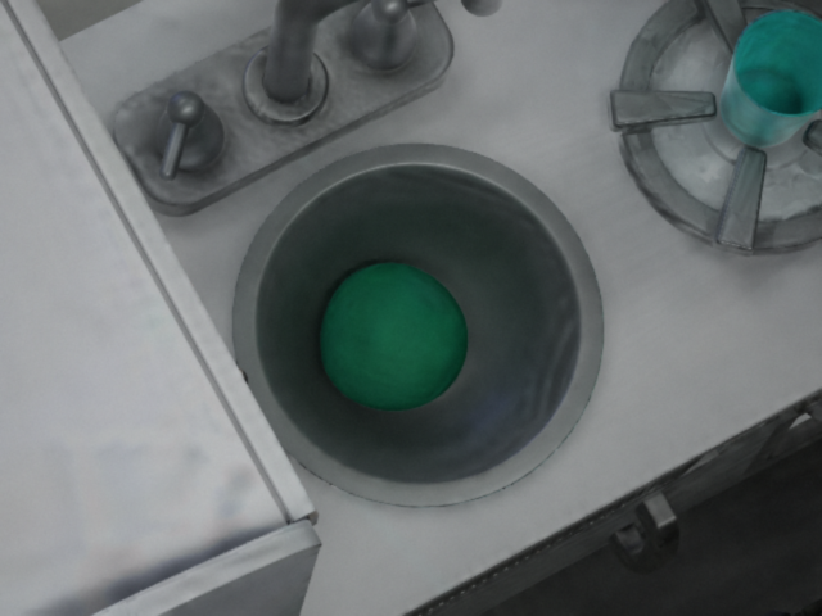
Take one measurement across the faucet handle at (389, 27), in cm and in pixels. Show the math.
Actual size ≈ 3.0 cm
Edges: (359, 14), (417, 40)
Apparent size = sqrt((417 - 359)^2 + (40 - 14)^2) = 64 px
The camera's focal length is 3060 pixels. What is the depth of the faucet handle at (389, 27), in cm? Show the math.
Depth = focal length * actual size / apparent size = 3060 * 3.0 / 64 = 143.4 cm
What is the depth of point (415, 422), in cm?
141.3
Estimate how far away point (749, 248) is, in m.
1.356
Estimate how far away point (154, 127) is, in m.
1.362
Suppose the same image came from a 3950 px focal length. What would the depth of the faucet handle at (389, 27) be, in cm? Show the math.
Depth = focal length * actual size / apparent size = 3950 * 3.0 / 64 = 185.2 cm
